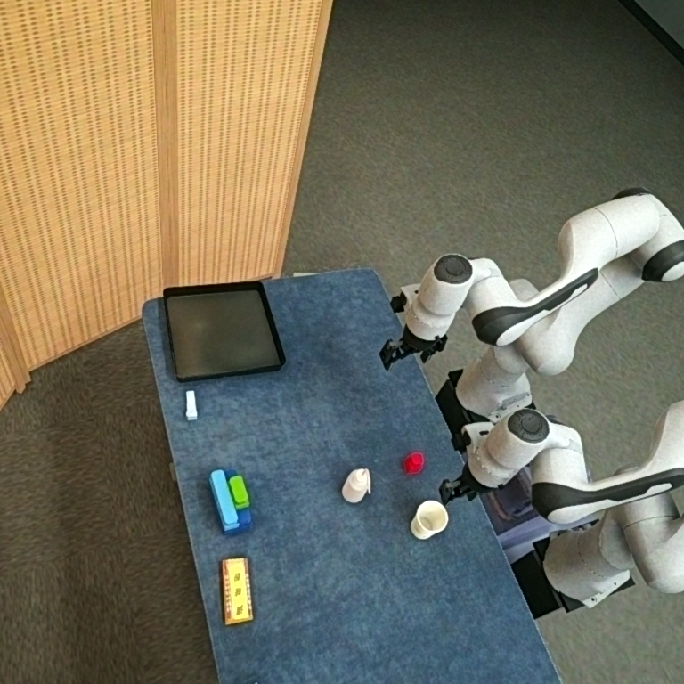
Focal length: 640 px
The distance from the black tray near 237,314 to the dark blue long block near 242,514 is 0.59 m.
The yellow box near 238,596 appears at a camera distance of 1.35 m.
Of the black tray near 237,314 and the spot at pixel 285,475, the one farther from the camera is the black tray near 237,314.
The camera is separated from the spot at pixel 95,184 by 1.90 m.
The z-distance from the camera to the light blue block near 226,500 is 1.40 m.
